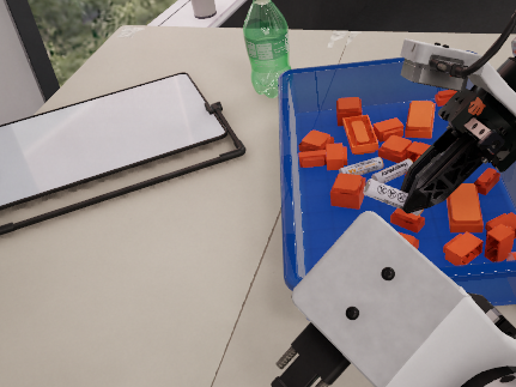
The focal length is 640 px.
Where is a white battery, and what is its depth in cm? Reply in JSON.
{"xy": [395, 195], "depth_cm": 51.2}
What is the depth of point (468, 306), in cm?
23.0
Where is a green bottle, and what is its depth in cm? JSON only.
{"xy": [274, 54], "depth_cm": 83.6}
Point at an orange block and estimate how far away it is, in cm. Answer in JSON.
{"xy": [353, 193], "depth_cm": 67.5}
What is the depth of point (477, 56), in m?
0.460
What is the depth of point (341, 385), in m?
0.526
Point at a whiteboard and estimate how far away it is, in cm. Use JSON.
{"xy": [135, 114], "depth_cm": 88.0}
